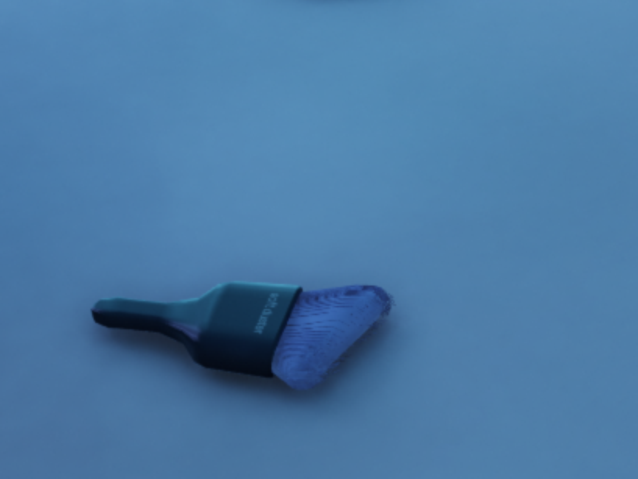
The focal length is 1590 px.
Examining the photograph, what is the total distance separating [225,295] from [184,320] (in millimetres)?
18

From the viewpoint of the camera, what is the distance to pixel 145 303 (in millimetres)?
577

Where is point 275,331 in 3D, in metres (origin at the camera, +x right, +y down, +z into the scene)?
(-0.015, 0.032, 0.553)

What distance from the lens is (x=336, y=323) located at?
55.5 centimetres

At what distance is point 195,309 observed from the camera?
0.570 meters

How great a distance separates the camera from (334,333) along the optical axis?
55.3 centimetres

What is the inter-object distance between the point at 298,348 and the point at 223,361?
2.7 cm

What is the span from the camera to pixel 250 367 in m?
0.549

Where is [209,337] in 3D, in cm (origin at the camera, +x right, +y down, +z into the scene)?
(-3.8, 3.4, 55.3)

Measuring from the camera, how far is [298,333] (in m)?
0.553

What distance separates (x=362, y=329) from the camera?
1.857 feet

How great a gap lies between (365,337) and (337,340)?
2.1 cm

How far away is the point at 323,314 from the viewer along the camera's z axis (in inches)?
22.06

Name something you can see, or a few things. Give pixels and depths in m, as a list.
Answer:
- small black brush (306, 347): 0.543 m

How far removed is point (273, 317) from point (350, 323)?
0.089 feet
